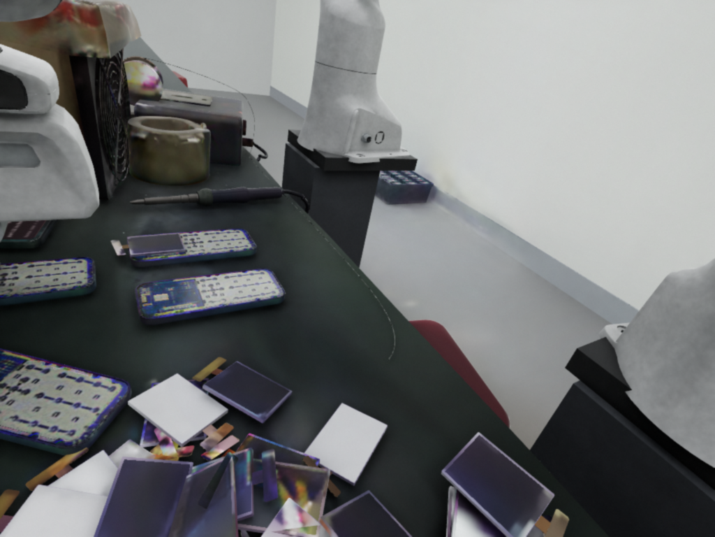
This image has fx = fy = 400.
Prompt: What's farther from the viewpoint: the hollow cylinder seen at (156,149) or the circuit board seen at (56,418)?
Response: the hollow cylinder

Prompt: At what distance from the camera does pixel (623,522) appear?
Response: about 0.314 m

Prompt: need distance the hollow cylinder seen at (156,149) to pixel (271,477)
Response: about 0.436 m

Prompt: How far off is the loose screen seen at (165,412) from the circuit board seen at (56,418)?
Response: about 0.054 m

